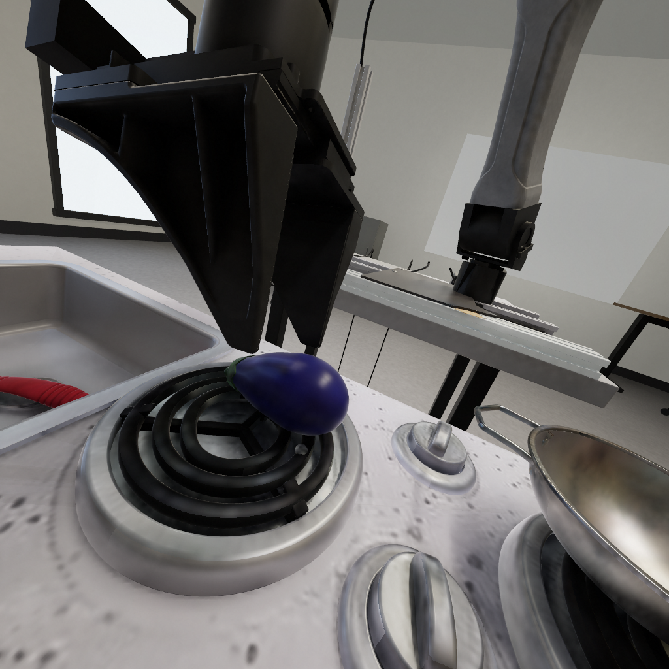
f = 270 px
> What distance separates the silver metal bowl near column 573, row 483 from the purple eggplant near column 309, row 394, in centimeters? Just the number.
14.7
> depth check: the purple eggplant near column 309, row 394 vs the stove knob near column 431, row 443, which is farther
stove knob
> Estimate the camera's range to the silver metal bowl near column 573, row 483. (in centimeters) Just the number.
14.2
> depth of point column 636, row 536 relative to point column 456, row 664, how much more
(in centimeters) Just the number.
5.0
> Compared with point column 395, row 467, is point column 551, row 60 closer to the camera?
No.
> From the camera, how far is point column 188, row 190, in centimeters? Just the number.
10.4
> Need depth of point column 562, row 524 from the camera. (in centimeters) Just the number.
9.9
